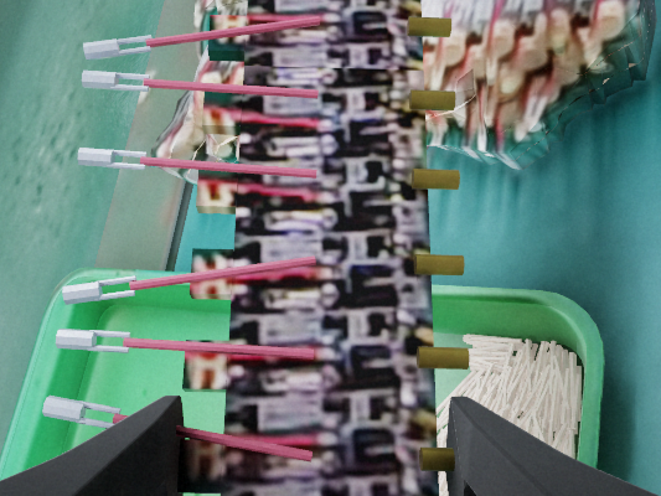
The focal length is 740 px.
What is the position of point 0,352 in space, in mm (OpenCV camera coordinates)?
(-169, 54, 379)

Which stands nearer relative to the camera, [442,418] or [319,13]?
[319,13]

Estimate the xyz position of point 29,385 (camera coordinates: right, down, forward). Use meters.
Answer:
(-0.118, 0.054, 0.291)

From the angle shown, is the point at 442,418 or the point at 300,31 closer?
the point at 300,31

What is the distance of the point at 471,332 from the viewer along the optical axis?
227 millimetres

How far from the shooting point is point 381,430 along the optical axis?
11.9 centimetres

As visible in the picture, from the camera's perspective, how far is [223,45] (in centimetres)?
14.1

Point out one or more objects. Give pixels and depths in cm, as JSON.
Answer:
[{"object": "stacked circuit board panels", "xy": [510, 146], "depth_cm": 22.7}, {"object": "circuit board panel", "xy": [334, 412], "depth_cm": 12.0}]

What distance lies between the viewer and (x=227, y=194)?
5.15 inches

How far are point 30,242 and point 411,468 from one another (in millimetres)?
334

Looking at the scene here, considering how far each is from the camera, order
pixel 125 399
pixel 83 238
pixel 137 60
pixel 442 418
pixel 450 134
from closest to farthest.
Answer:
pixel 442 418, pixel 450 134, pixel 125 399, pixel 83 238, pixel 137 60

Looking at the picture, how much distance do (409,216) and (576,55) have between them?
11.7cm

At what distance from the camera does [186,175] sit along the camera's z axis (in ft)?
0.97

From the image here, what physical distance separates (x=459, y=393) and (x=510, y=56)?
102 millimetres

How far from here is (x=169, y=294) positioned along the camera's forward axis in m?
0.28

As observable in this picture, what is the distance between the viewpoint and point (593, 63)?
0.22m

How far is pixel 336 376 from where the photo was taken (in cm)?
12.2

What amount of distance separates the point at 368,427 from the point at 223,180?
0.05 metres
